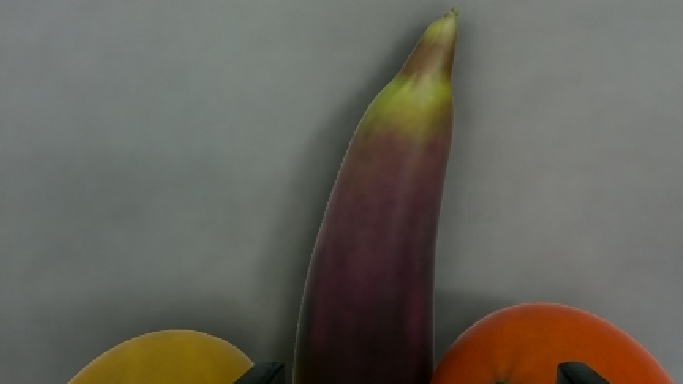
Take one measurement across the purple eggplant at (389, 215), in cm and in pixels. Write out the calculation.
Real size ≈ 3.4 cm
Opposite edges: (325, 210), (439, 219)
Size in pixels = √((439 - 325)² + (219 - 210)²) = 114 px
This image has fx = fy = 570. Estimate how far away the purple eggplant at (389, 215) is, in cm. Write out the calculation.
Depth = focal length · real size / size in pixels = 570 · 3.4 / 114 = 17.0 cm
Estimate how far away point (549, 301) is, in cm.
20.1
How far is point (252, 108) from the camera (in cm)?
19.2
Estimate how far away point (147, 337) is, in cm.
17.7
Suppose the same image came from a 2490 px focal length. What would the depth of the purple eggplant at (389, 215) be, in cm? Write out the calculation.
Depth = focal length · real size / size in pixels = 2490 · 3.4 / 114 = 74.3 cm
